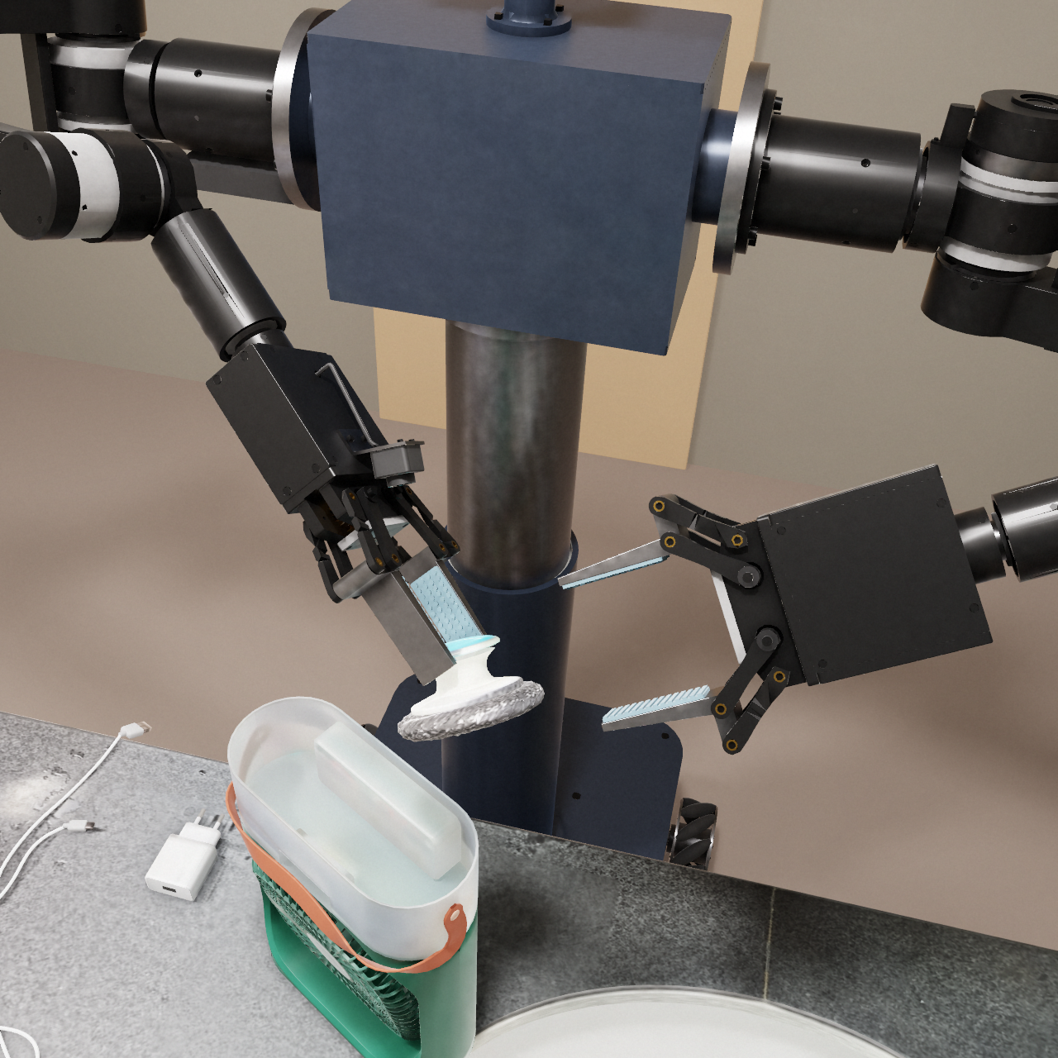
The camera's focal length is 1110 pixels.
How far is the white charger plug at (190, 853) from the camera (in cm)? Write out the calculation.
Actual size ≈ 4.6 cm
Edges: (167, 840), (213, 866)
Size in the image = √((213 − 167)² + (866 − 840)²) = 53 px
Depth = focal length × actual size / size in the image = 1110 × 4.6 / 53 = 96.3 cm
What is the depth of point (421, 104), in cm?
85.1
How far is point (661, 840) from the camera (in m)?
1.62
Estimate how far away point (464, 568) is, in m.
1.19
